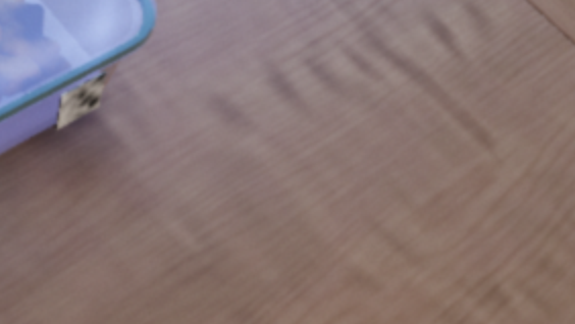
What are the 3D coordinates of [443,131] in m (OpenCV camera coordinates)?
(0.087, -0.017, 0.569)

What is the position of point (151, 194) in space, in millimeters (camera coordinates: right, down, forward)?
(-68, 16, 496)

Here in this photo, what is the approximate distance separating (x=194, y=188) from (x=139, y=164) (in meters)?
0.031

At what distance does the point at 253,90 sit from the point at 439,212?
11.9 centimetres

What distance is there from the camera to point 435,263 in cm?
52.2

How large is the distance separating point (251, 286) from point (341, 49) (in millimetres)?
164

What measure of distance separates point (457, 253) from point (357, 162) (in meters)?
0.070

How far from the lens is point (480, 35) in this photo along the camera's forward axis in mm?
616

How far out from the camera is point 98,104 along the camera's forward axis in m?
0.497

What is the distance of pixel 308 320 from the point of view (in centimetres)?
48.5

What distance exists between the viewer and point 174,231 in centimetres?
48.9

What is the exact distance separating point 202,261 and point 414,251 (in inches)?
4.43

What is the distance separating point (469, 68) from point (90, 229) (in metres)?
0.253

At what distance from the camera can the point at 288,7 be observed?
0.585m

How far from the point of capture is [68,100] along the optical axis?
469mm

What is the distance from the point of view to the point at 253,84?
1.801 ft

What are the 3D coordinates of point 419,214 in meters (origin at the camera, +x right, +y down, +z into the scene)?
(0.069, 0.028, 0.535)

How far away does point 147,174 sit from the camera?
0.501 meters
